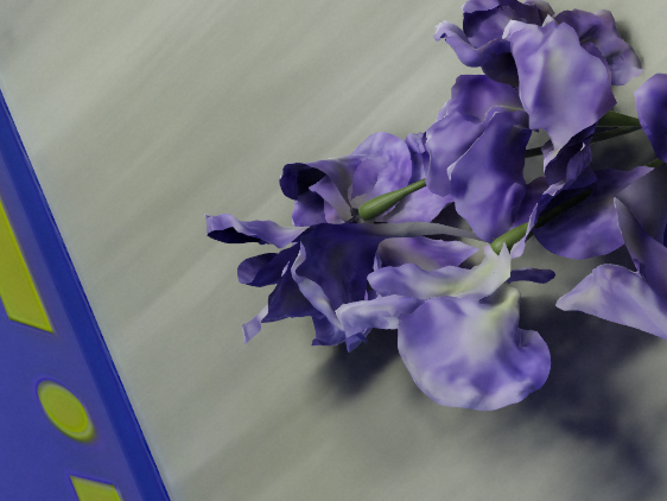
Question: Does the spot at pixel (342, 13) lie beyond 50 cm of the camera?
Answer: yes

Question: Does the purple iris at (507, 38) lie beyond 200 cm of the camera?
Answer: no

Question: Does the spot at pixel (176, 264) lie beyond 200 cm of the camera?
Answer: no

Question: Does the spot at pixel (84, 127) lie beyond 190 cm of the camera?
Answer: no

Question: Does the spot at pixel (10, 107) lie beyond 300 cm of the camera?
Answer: no

